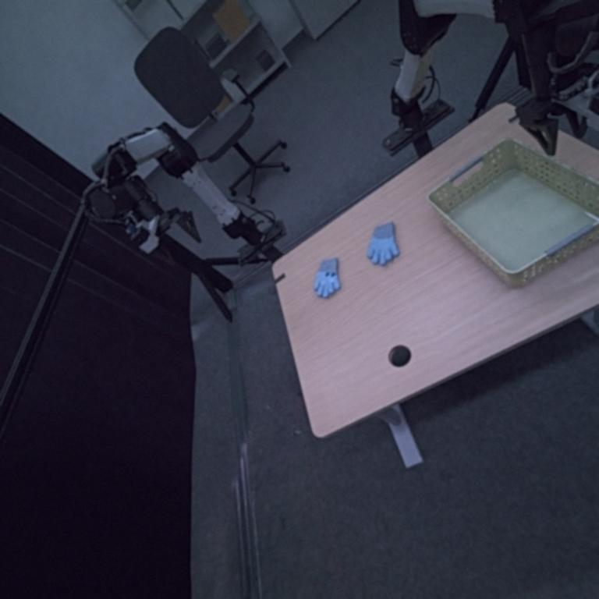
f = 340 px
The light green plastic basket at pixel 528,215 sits 70.3 centimeters from the camera.
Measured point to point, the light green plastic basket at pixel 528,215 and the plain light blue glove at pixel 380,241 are 32.4 centimeters apart.
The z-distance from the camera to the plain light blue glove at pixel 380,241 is 88.6 centimeters.
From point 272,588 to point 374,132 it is 246.9 centimeters.
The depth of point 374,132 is 223.6 centimeters.
